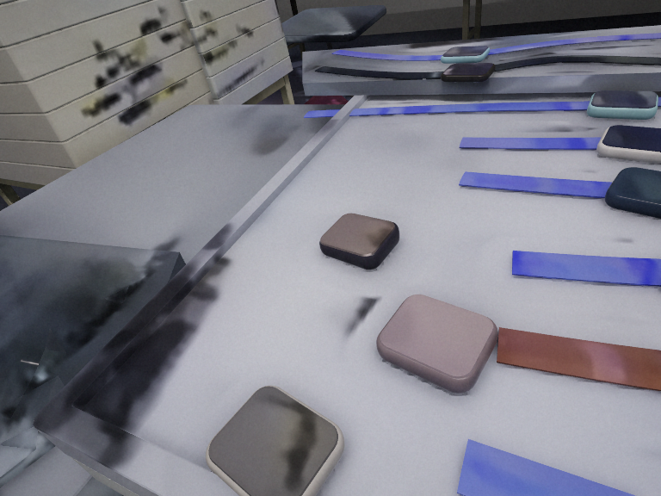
> How much farther off is the spot at (x=188, y=168) than the watch at (x=615, y=102) (mm)? Return JSON.
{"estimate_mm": 211}
> Need depth of the spot at (x=35, y=47) from the camera. Measure in mm. Return JSON.
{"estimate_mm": 589}
> Which is farther away in this picture, the spot at (x=640, y=182) or the spot at (x=284, y=393)? Return JSON.
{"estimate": "spot at (x=640, y=182)"}
> Which is the more distant of the spot at (x=413, y=229) and the spot at (x=256, y=201)? Return JSON.
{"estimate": "spot at (x=256, y=201)"}
> Work out how far the spot at (x=133, y=323) is from the camera's viewpoint. Measure in mm. Return JSON.
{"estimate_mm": 229}
